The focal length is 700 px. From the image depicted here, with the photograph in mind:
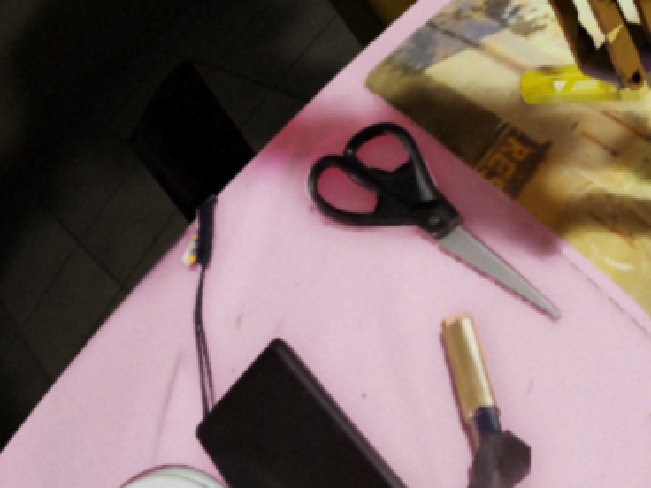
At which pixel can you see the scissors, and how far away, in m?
(421,207), 0.412 m

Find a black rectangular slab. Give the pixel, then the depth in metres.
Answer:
(275, 405), 0.391 metres

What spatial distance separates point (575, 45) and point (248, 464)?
0.277 meters

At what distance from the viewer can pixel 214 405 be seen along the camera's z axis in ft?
1.364

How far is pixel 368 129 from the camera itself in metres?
0.469

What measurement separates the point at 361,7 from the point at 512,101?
0.441 metres

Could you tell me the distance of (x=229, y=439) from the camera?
0.398 metres

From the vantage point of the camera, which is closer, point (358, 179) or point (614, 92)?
point (614, 92)

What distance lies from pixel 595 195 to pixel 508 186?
5.3 cm

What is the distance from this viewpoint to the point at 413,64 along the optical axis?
0.491 meters

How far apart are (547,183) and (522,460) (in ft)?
0.526

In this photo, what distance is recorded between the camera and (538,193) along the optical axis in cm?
38.2

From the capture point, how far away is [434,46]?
48.9cm

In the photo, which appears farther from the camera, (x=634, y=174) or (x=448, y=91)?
(x=448, y=91)

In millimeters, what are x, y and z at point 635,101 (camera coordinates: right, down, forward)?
(178, -88, 378)

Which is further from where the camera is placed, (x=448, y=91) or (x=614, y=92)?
(x=448, y=91)

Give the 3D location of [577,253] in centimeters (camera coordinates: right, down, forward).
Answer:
(13.1, 0.3, 35.0)

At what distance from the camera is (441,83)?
46.6 centimetres

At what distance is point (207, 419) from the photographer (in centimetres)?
41.3
